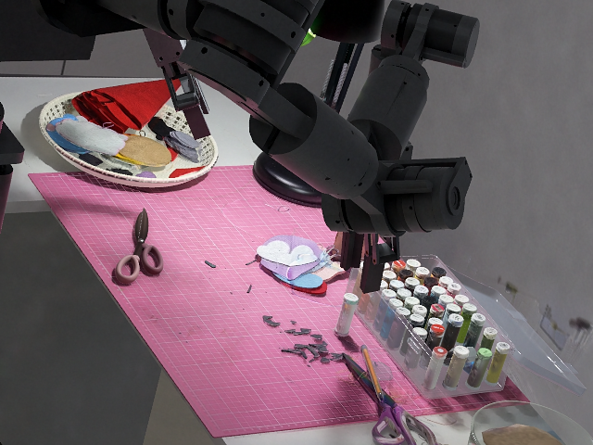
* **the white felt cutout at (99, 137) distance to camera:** 3.07 meters.
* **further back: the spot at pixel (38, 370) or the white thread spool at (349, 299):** The spot at pixel (38, 370).
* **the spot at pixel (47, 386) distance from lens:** 3.44 meters.
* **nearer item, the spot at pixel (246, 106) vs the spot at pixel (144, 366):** The spot at pixel (246, 106).
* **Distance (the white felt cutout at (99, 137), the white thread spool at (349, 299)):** 0.50 meters.
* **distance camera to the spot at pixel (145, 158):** 3.06 meters.
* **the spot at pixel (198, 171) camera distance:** 3.06 meters.
